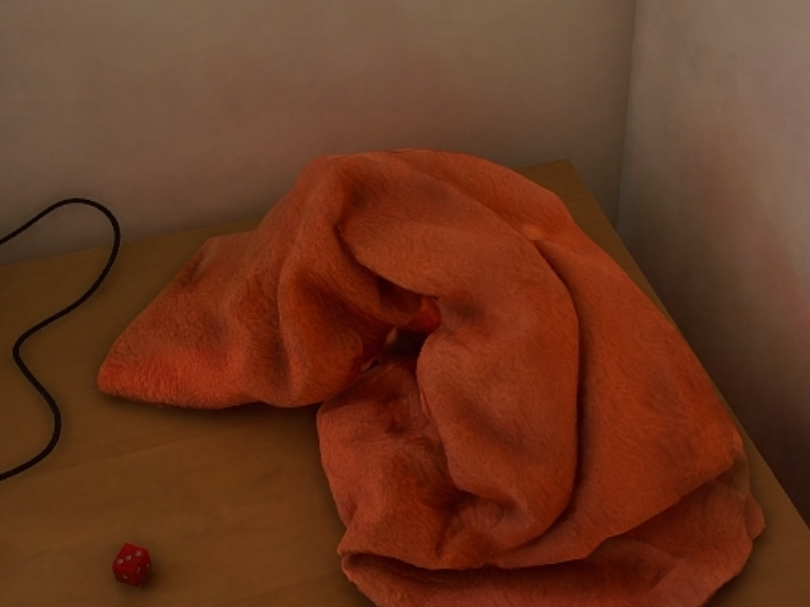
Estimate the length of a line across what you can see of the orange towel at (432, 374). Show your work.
Actual size ≈ 35.4 cm
Edges: (250, 231), (713, 595)
Size in the image = sqrt((713 - 250)^2 + (595 - 231)^2) = 589 px
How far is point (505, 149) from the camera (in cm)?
96.2
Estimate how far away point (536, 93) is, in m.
0.94
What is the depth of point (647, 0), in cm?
89.3
